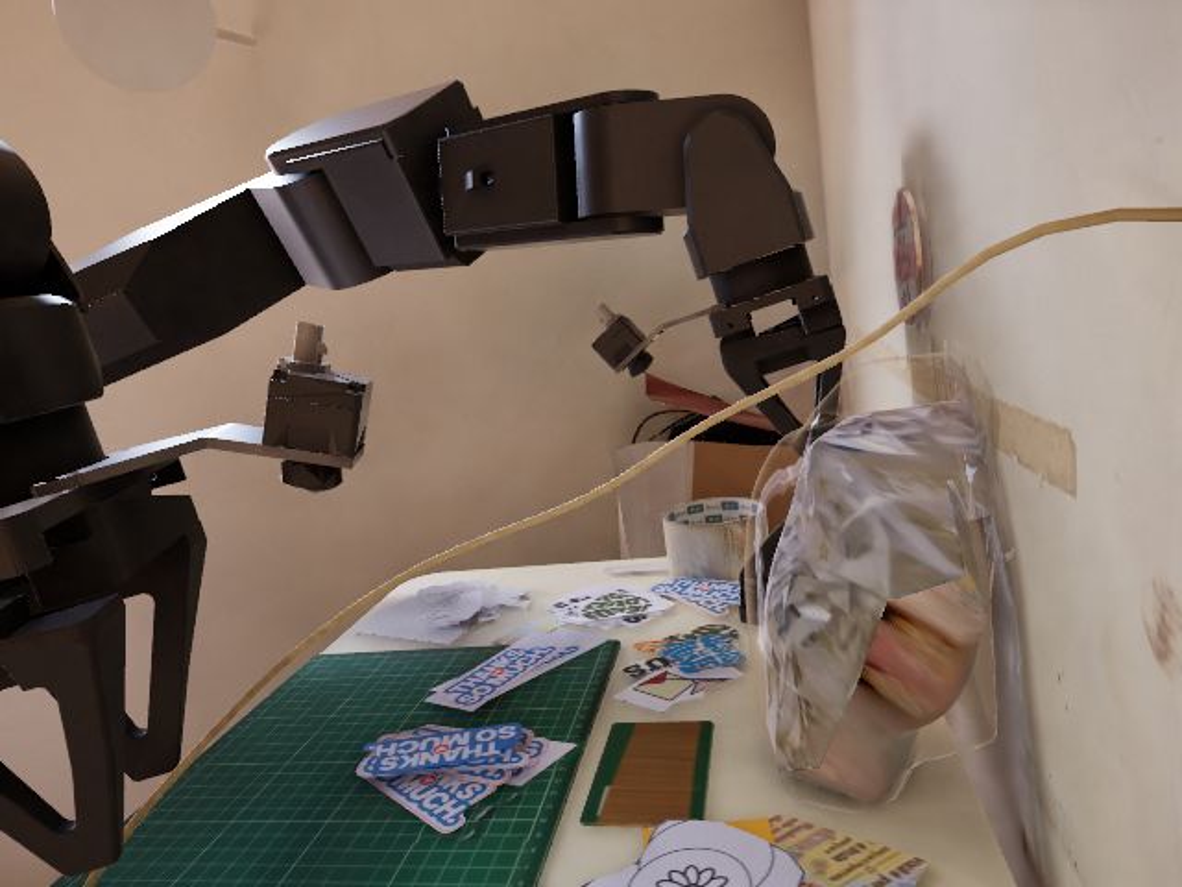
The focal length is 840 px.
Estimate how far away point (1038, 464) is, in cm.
27.2
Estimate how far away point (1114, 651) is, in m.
0.223
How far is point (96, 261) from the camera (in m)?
0.616
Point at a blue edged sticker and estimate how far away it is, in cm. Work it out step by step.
Position in the image: (484, 741)
Endpoints: (377, 758), (516, 738)
Span in pixels = √((516 - 377)² + (758 - 738)²) = 140 px
Real span ≈ 7.1 cm
Depth = focal length × real span / span in pixels = 840 × 7.1 / 140 = 42.6 cm
